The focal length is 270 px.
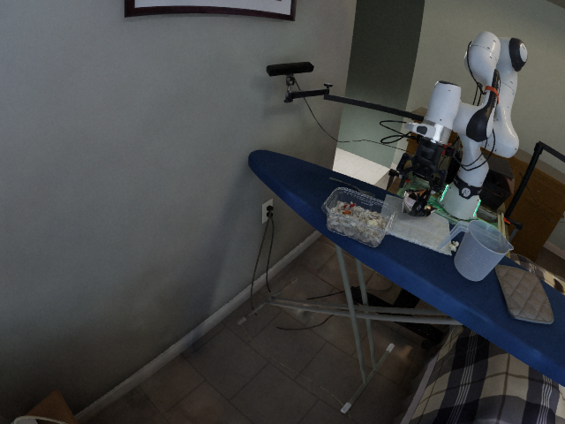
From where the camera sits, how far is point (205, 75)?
0.726 meters

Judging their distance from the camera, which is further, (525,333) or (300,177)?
(300,177)

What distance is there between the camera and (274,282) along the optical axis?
167.4 cm

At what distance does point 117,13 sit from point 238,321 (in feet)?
4.740

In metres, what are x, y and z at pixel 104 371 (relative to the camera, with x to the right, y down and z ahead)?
(-0.759, 0.680, 0.842)

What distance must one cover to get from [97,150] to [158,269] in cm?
50.7

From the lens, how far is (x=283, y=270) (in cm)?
175.6

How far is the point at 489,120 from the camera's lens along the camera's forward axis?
0.558m

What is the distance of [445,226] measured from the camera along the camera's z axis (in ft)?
2.484

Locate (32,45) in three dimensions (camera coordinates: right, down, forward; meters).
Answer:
(-0.525, -0.349, 0.314)

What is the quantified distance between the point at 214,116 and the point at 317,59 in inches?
23.97

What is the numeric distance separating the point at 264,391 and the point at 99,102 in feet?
4.344

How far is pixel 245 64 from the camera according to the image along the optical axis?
0.823m

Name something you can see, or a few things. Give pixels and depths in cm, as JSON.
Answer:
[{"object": "translucent measuring jug", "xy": [480, 236], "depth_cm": 60.6}, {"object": "beige quilted pot holder", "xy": [527, 305], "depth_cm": 48.5}, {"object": "clear plastic box", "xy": [360, 230], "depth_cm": 64.0}]

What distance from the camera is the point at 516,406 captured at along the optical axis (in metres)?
0.409

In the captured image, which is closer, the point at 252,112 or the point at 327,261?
the point at 252,112

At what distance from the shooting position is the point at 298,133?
1257mm

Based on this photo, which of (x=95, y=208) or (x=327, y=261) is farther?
(x=327, y=261)
